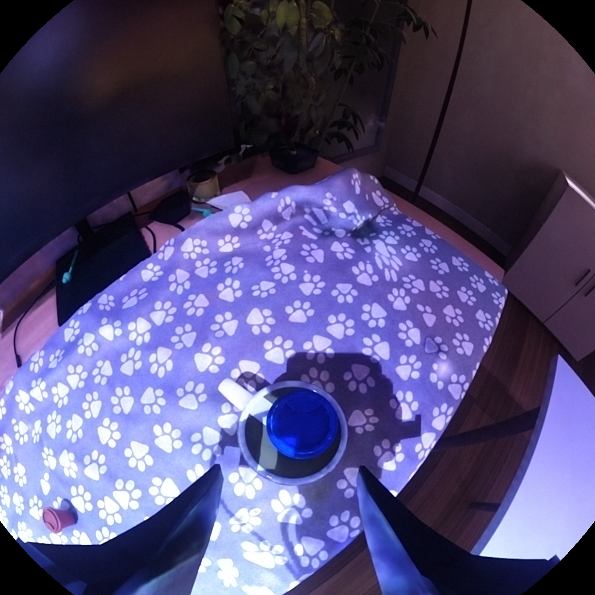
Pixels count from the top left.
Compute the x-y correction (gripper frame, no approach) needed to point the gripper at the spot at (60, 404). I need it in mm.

left 312 / down 92

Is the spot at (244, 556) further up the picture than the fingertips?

no

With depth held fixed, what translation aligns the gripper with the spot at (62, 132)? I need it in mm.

left 287 / up 257

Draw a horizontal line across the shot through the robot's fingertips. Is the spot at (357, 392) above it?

yes

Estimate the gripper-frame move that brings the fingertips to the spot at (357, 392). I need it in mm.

right 68 / down 60 / forward 163

